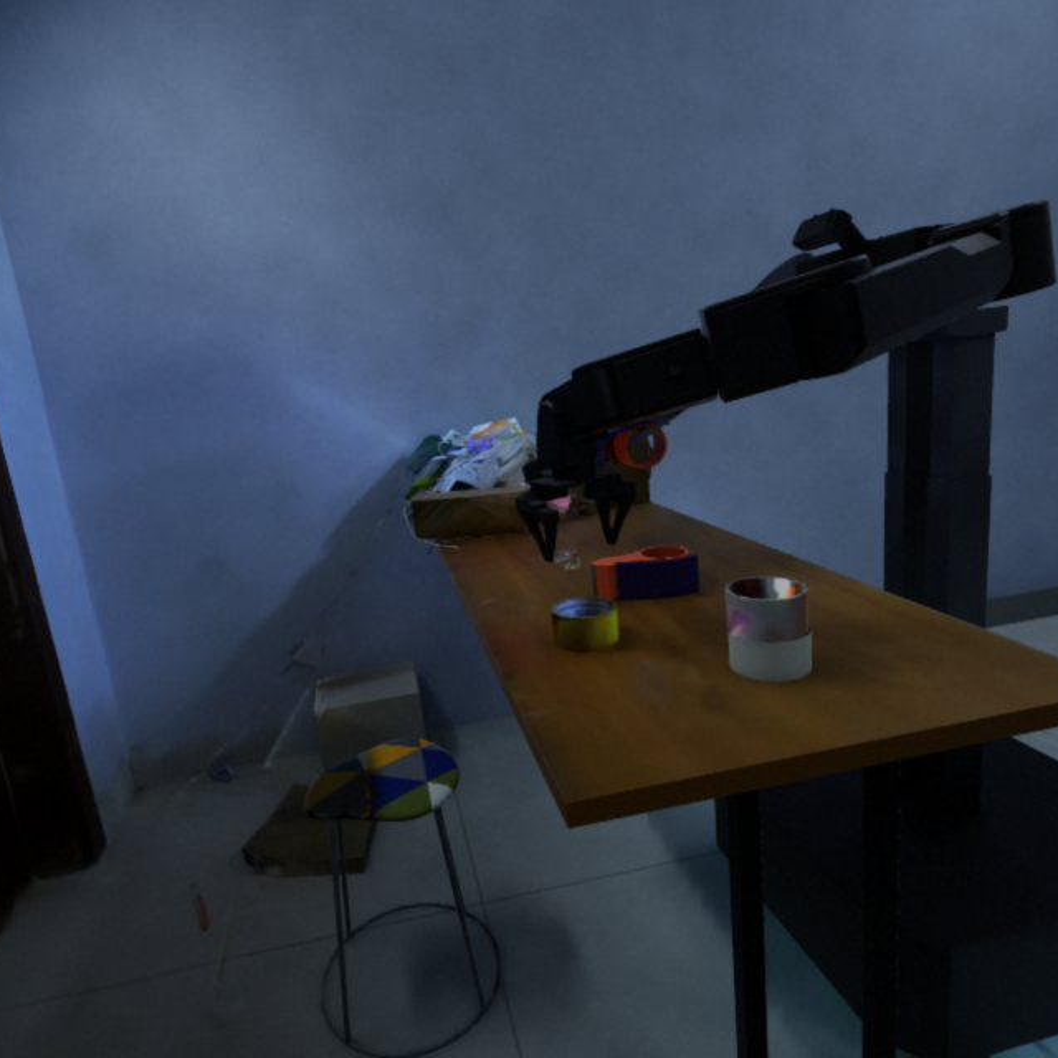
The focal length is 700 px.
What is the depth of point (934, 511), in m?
1.15
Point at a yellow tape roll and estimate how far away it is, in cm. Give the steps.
Position in the image: (582, 632)
Endpoints: (552, 626), (618, 621)
Size in pixels = √((618 - 552)² + (626 - 621)²) = 66 px
True size ≈ 8.5 cm
Depth = focal length · true size / size in pixels = 700 · 8.5 / 66 = 90.2 cm
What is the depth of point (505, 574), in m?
1.27
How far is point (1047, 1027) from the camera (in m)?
1.05
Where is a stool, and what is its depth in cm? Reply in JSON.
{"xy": [389, 779], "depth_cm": 125.0}
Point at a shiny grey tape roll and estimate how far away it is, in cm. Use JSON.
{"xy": [751, 605], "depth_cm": 74.3}
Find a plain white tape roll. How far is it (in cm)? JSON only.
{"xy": [781, 667], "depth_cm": 74.7}
